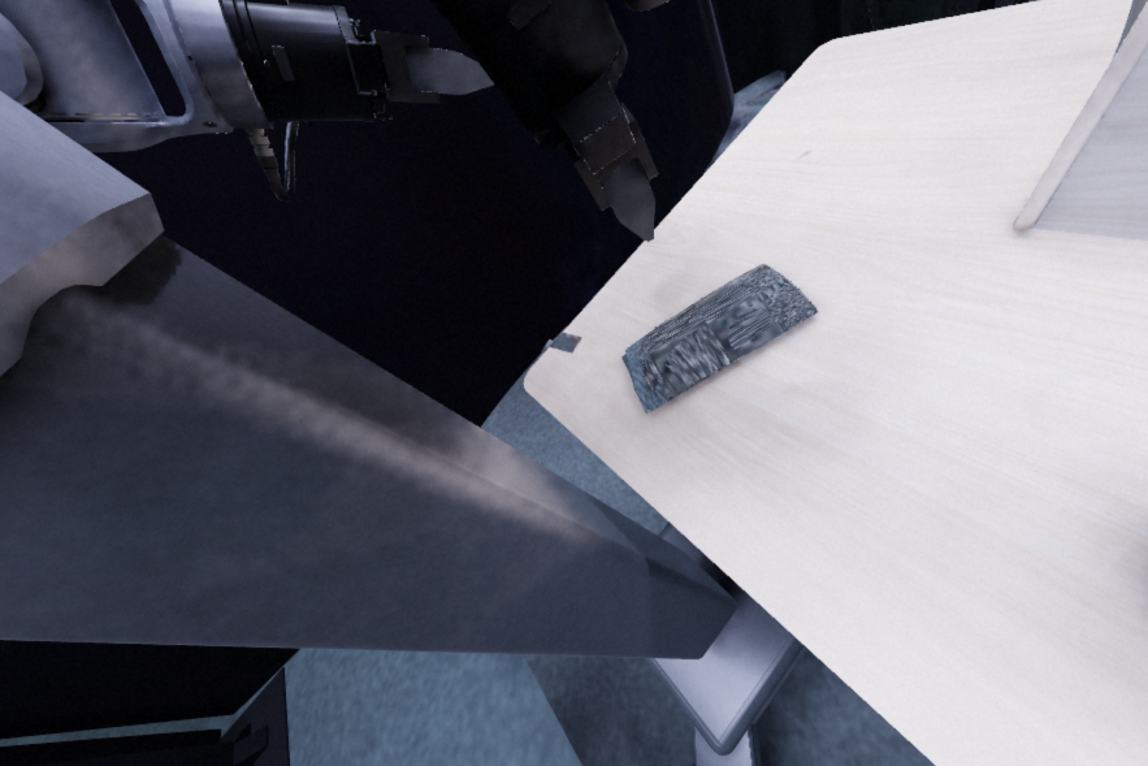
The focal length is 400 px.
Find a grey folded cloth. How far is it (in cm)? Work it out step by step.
Pixel: (683, 355)
Edge pixels: (631, 381), (794, 284)
Size in the image = √((794 − 631)² + (381 − 284)²) = 190 px
Real size ≈ 15.6 cm
Depth = focal length × real size / size in the image = 400 × 15.6 / 190 = 32.8 cm
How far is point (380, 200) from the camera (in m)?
0.991
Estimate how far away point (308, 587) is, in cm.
15.7
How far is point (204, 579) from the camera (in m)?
0.133
